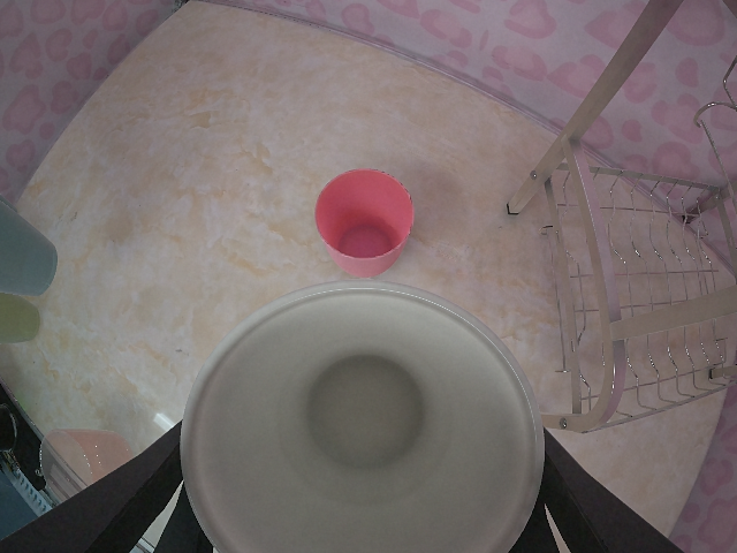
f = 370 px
range delta the pink cup at pixel (365, 202) minus pixel (407, 452): 194 mm.
the silver dish rack at pixel (651, 22) depth (from camera): 129 mm.
pixel (323, 115) camera distance: 426 mm.
pixel (462, 538) distance to camera: 79 mm.
